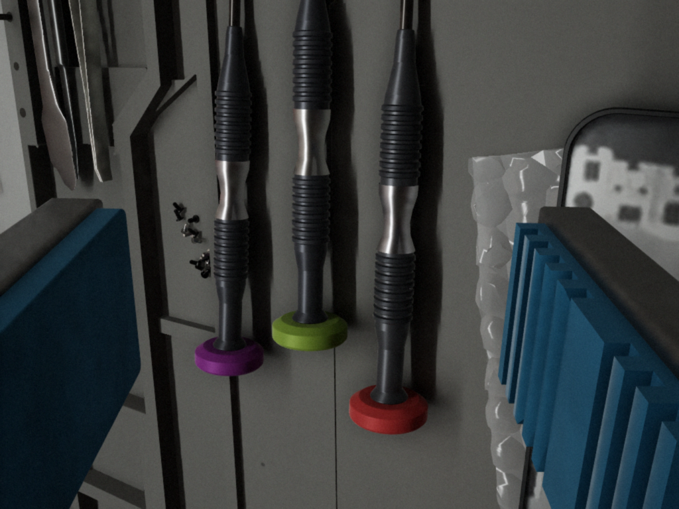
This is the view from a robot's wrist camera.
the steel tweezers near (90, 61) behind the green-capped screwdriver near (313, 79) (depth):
0.042 meters
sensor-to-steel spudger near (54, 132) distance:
0.221 meters
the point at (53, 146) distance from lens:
0.223 meters
